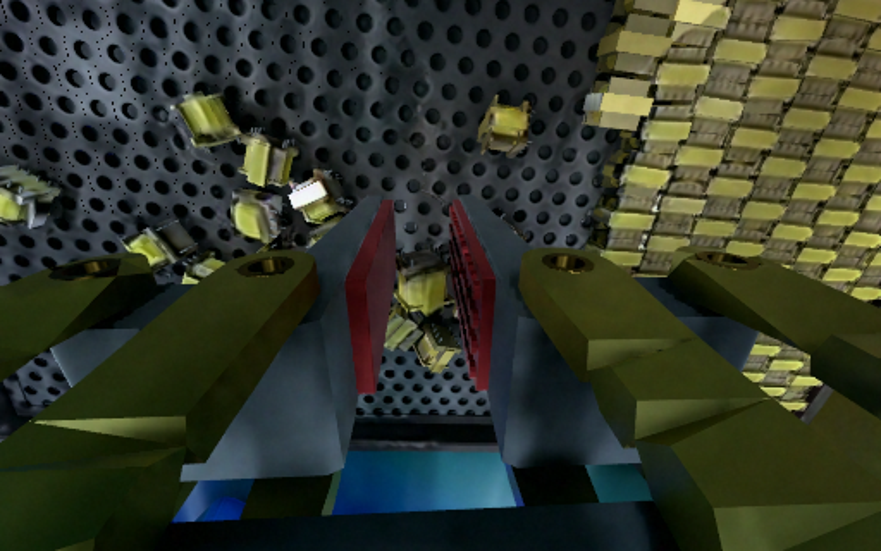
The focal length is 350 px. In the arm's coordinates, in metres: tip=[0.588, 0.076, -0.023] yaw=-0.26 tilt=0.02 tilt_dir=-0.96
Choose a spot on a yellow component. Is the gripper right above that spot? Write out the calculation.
Yellow component: at (658, 247)
Where the gripper would land: (420, 203)
Error right in the picture ≈ 0.095 m
Error up in the picture ≈ -0.016 m
Picture right, in the arm's axes = (cos(yaw), sin(yaw)) = (cos(-0.26), sin(-0.26)) = (0.966, -0.257)
Picture up, in the arm's axes = (-sin(yaw), cos(yaw)) = (0.257, 0.966)
Move = error right × picture right + error up × picture up = 0.095 × (0.966, -0.257) + (-0.016) × (0.257, 0.966) = (0.088, -0.040) m
New position = tip + move = (0.588, 0.076) + (0.088, -0.040) = (0.676, 0.036) m
Distance to move = √(0.088² + (-0.040)²) = 0.097 m
Lined up (within 0.02 m)? 0.097 ≥ 0.02, so no
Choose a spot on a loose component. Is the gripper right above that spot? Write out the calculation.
Loose component: at (155, 240)
Where the gripper would land: (420, 203)
Error right in the picture ≈ -0.096 m
Error up in the picture ≈ -0.009 m
Picture right, in the arm's axes = (cos(yaw), sin(yaw)) = (cos(-0.26), sin(-0.26)) = (0.966, -0.257)
Picture up, in the arm's axes = (-sin(yaw), cos(yaw)) = (0.257, 0.966)
Move = error right × picture right + error up × picture up = -0.096 × (0.966, -0.257) + (-0.009) × (0.257, 0.966) = (-0.095, 0.016) m
New position = tip + move = (0.588, 0.076) + (-0.095, 0.016) = (0.493, 0.092) m
Distance to move = √((-0.095)² + 0.016²) = 0.096 m
Lined up (within 0.02 m)? 0.096 ≥ 0.02, so no
